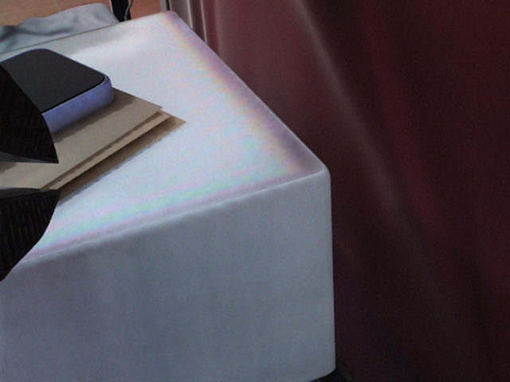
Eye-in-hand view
Distance from the jaw tips to the brown envelope @ 158,118 along the approach axis in centimetres? Leave out the unit.
9.7
Verify: TCP axis passes within 2.2 cm of point 153,271.
no
I'd like the distance from the camera to point 153,271. Answer in centimetres. Leave out the unit.
23.2
In the gripper's frame of reference, is the brown envelope @ 158,118 up or down from the jaws' axis, and how much in centimetres?
3.0 up
Tell me the along-axis distance from the gripper's tips to point 331,258. Answer in centimetres. Leave out the unit.
10.1
In this image, is point 149,127 less than 23 cm from the tips of the fingers?
yes
